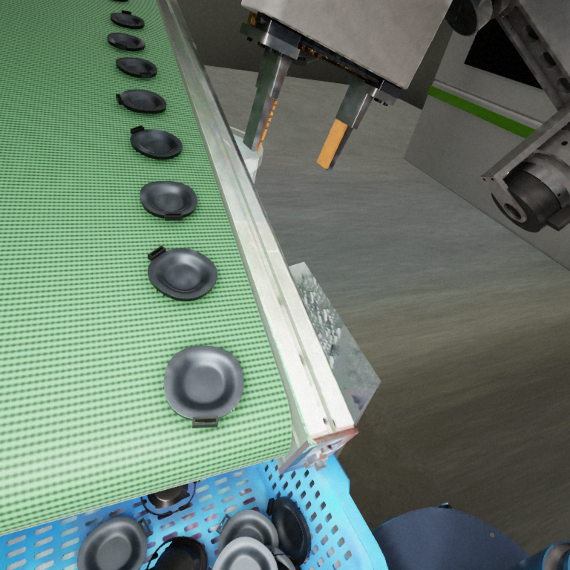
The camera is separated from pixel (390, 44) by 261 mm.
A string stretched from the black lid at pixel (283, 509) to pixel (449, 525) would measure 736 mm.
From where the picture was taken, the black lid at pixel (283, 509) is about 413 mm away.
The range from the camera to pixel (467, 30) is 461 mm.
